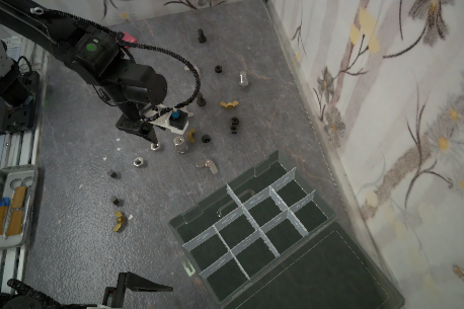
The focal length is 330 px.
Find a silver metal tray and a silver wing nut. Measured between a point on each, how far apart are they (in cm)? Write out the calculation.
Silver metal tray: at (10, 171), depth ≈ 80.6 cm
Silver wing nut: at (209, 163), depth ≈ 78.4 cm
Gap in the image plane ≈ 49.3 cm
Depth gap = 80.6 − 78.4 = 2.2 cm
Total distance = √(gap in the image plane² + depth gap²) = √(49.3² + 2.2²) = 49.3 cm
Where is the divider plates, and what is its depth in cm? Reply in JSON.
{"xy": [191, 244], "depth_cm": 67.3}
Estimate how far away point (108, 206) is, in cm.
76.2
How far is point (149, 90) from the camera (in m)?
0.578
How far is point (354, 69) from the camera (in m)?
0.662
